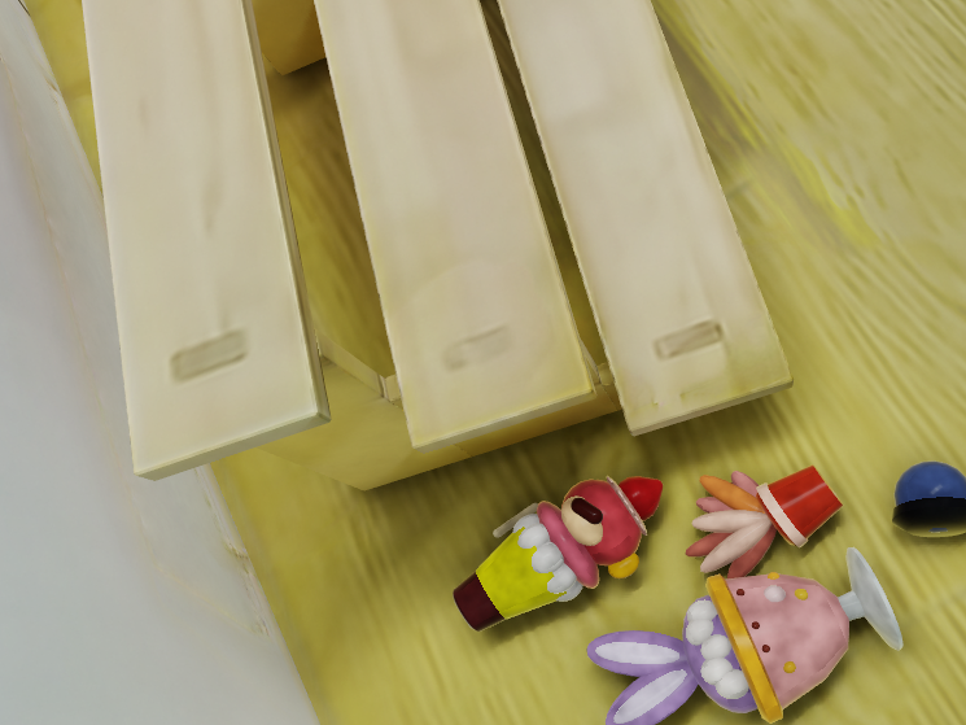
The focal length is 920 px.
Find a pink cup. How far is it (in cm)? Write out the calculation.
Pixel: (746, 667)
Edges: (636, 676), (891, 610)
Size in pixels = √((891 − 636)² + (676 − 610)²) = 263 px
Physical size ≈ 9.2 cm
Distance from the camera = focal length × physical size / size in pixels = 920 × 9.2 / 263 = 32.2 cm
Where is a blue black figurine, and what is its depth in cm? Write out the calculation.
Pixel: (922, 485)
Edges: (938, 461), (938, 536)
Size in pixels = 536 − 461 = 75 px
Physical size ≈ 2.8 cm
Distance from the camera = focal length × physical size / size in pixels = 920 × 2.8 / 75 = 34.3 cm
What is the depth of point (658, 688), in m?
0.332
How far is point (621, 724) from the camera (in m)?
0.332
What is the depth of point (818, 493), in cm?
33.5
